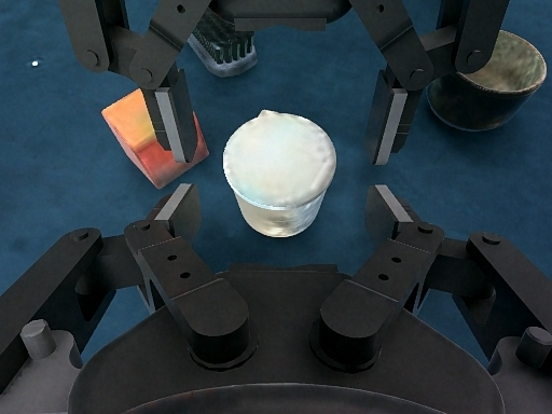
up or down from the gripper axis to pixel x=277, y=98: up
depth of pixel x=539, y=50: 26 centimeters
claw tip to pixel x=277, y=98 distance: 11 centimeters
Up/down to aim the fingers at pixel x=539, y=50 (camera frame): up
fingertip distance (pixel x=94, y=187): 13 centimeters
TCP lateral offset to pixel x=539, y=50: right by 20 centimeters
